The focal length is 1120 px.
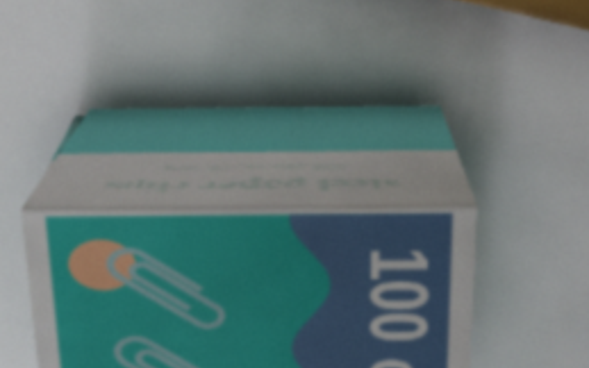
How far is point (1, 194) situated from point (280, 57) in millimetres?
64

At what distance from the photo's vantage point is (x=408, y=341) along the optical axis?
0.581 ft

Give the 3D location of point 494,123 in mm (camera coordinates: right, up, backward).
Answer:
(40, 12, -223)

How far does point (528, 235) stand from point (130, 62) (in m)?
0.09

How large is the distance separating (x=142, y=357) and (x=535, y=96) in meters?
0.10

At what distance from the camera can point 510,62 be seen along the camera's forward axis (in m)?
0.22

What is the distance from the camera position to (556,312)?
0.24 meters

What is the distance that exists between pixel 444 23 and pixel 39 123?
0.271 ft

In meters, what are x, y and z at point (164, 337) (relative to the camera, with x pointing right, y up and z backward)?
(-0.020, -0.024, -0.178)

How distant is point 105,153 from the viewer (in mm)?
196

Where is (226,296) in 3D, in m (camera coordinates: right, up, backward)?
(-0.011, -0.018, -0.175)

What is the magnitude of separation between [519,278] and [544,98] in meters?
0.04

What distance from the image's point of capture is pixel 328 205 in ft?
0.56

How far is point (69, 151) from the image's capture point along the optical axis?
197mm

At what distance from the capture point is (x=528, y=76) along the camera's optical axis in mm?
220

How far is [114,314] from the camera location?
177 millimetres

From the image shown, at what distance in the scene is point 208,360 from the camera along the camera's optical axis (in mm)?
179
